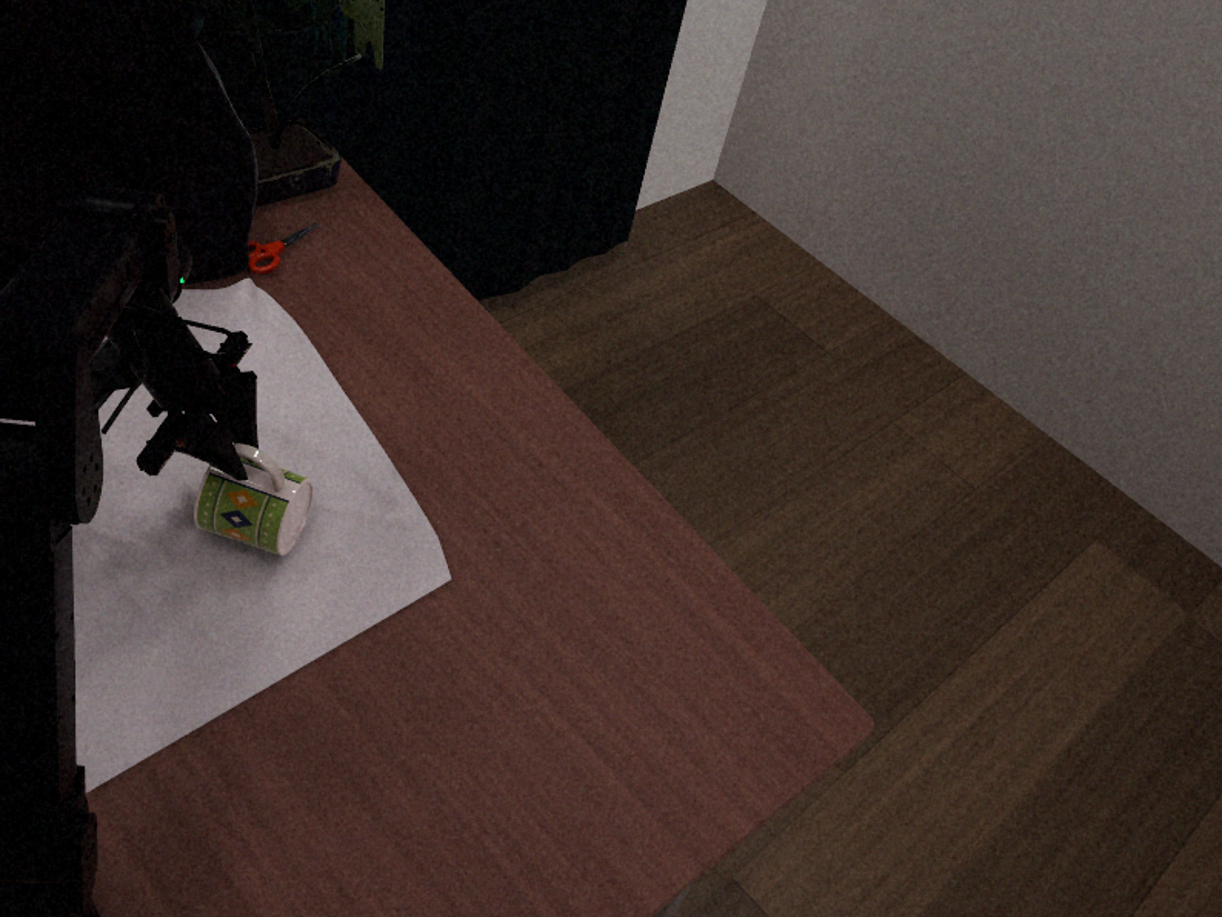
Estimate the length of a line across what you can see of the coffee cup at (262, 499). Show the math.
Physical size: about 11.1 cm
Edge pixels: (201, 479), (309, 515)
Apparent size = sqrt((309 - 201)^2 + (515 - 479)^2) = 114 px
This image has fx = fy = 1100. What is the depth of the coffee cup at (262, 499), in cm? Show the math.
Depth = focal length * physical size / apparent size = 1100 * 11.1 / 114 = 107.1 cm
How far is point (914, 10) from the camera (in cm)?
235.3
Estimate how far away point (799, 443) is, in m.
2.389
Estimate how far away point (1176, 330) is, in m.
2.246
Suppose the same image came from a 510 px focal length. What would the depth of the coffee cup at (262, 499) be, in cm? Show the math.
Depth = focal length * physical size / apparent size = 510 * 11.1 / 114 = 49.7 cm
